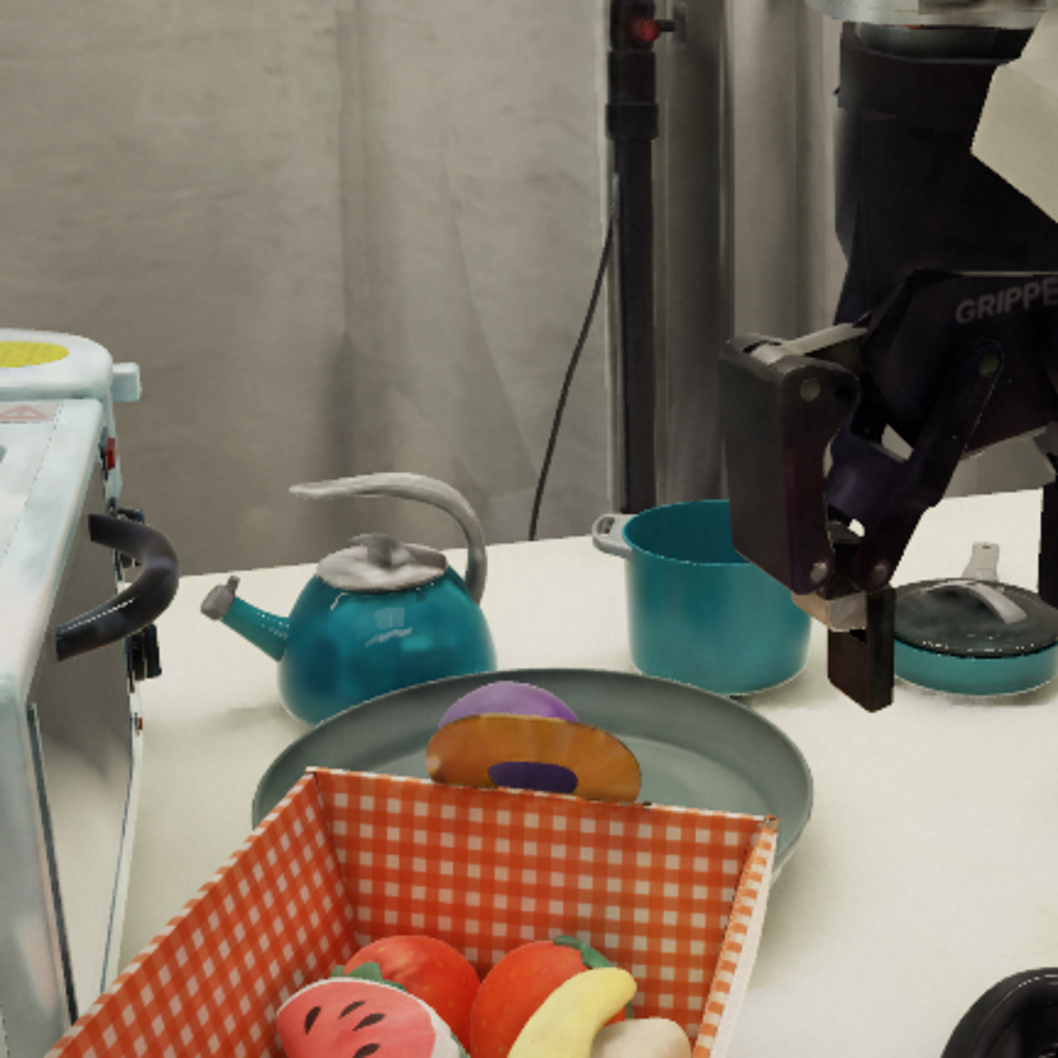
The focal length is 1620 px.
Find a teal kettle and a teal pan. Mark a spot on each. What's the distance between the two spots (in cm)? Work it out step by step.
Teal kettle: at (375, 562), depth ≈ 87.2 cm
Teal pan: at (922, 623), depth ≈ 92.3 cm
Gap in the image plane ≈ 30.2 cm
Depth gap = 92.3 − 87.2 = 5.1 cm
Distance = √(gap in the image plane² + depth gap²) = √(30.2² + 5.1²) = 30.6 cm
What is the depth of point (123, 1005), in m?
0.475
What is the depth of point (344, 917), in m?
0.601
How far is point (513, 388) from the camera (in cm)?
159.2
